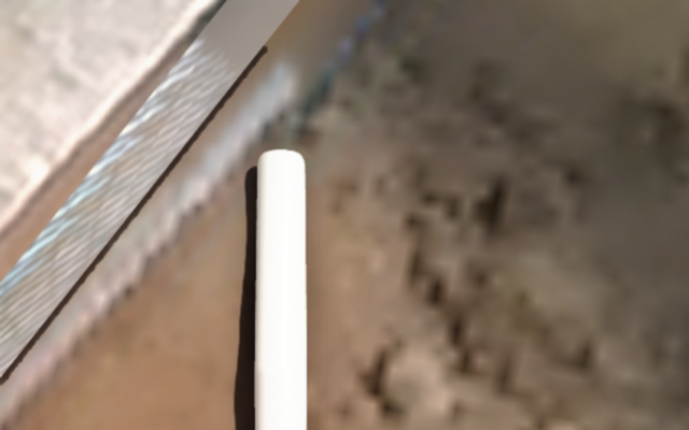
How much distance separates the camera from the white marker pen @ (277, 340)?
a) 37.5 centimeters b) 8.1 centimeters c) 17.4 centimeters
c)
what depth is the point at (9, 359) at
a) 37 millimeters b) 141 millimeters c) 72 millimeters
b)
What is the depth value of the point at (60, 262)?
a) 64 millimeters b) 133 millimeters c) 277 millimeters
b)
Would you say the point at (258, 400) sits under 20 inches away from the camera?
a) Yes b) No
a)
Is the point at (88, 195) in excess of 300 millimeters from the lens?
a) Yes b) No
b)
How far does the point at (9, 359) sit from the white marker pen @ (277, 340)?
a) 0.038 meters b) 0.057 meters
b)
